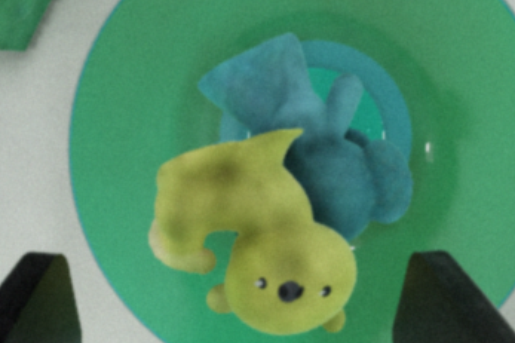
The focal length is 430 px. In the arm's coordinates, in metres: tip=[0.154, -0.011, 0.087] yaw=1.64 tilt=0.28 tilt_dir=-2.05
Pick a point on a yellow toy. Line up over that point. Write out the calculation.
Yellow toy: at (226, 190)
Spot straight below the gripper: (278, 197)
Error right in the picture ~ -0.017 m
Error up in the picture ~ 0.001 m
Picture right, in the arm's axes = (cos(yaw), sin(yaw)) = (cos(1.64), sin(1.64)) = (-0.069, 0.998)
Picture up, in the arm's axes = (-sin(yaw), cos(yaw)) = (-0.998, -0.069)
Move = error right * picture right + error up * picture up = -0.017 * (-0.069, 0.998) + 0.001 * (-0.998, -0.069) = (0.000, -0.017) m
Target = tip + move = (0.154, -0.011) + (0.000, -0.017) = (0.154, -0.028) m
Length of the move = sqrt(0.000**2 + (-0.017)**2) = 0.017 m
Lined up already (within 0.02 m)? 0.017 < 0.02, so yes
